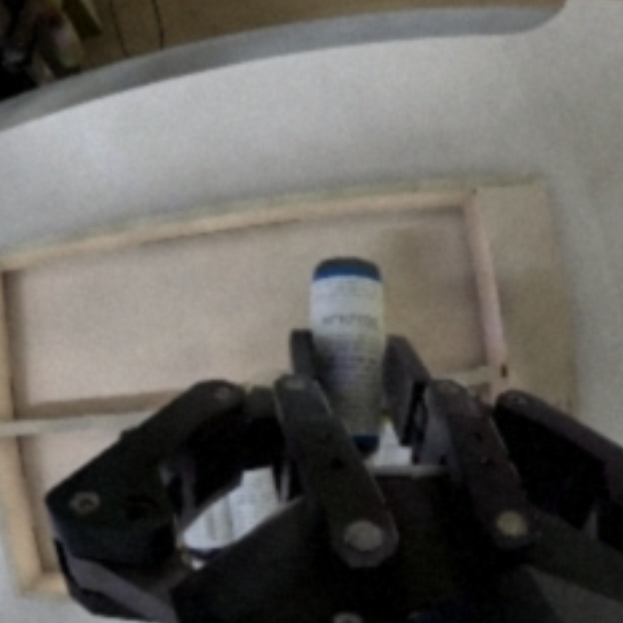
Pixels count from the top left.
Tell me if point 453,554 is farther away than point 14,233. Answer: no
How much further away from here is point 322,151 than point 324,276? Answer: 8.4cm
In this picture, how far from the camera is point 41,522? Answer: 22.5cm
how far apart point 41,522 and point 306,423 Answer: 20.8cm
